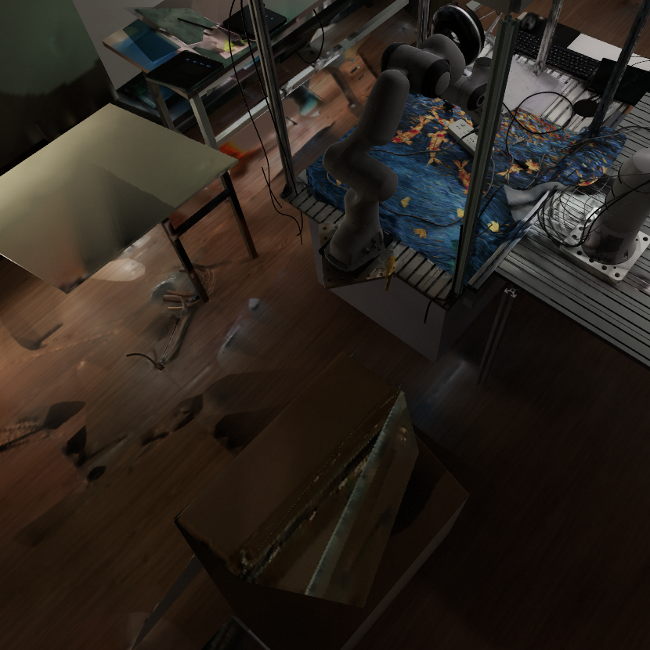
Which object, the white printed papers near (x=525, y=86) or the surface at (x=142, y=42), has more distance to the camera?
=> The surface at (x=142, y=42)
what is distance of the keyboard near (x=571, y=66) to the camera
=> ~8.1 ft
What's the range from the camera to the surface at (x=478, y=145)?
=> ~4.6 ft
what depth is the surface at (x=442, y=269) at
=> ~6.8 ft
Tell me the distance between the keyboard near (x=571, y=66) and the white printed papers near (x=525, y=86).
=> ~0.7 ft
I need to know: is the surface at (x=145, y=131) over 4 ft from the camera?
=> Yes
